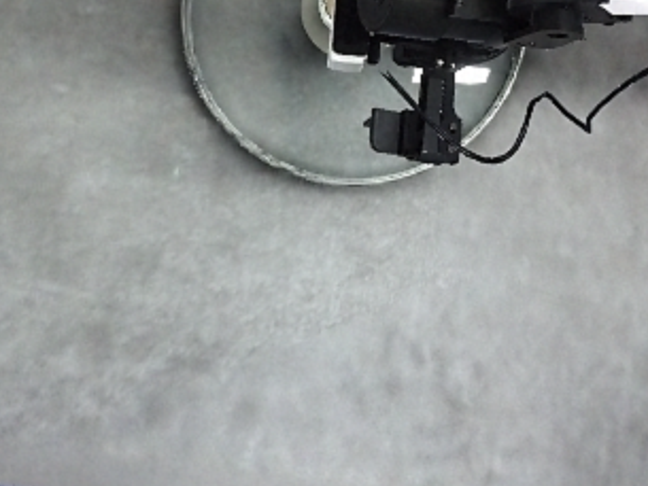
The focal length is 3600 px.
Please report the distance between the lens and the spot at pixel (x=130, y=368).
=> It's roughly 2.43 m from the lens.
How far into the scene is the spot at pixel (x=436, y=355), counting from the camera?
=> 2.43 m or so.
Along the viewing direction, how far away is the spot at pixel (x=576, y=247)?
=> Approximately 2.44 m.
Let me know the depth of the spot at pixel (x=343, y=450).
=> The depth is 2.42 m.
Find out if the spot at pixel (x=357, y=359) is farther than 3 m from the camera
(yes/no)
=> no
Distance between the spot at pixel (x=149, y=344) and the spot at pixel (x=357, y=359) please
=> It comes to 0.14 m.
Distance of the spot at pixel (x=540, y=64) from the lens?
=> That's 2.45 m.
